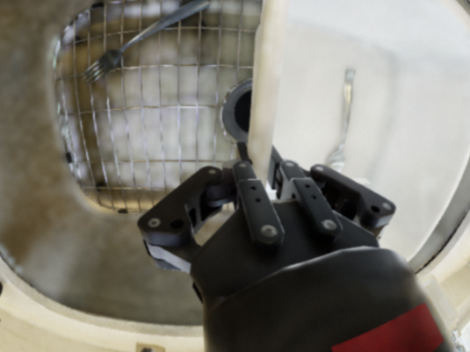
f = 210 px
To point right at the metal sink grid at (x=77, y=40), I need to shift 9.1 inches left and 5.2 inches up.
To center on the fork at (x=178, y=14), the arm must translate left.
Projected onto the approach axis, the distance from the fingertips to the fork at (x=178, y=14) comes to 5.5 inches.
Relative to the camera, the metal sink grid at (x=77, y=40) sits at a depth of 8.4 inches.
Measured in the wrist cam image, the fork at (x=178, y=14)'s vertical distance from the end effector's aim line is 5.5 inches up.
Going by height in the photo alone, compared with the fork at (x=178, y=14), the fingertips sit lower.
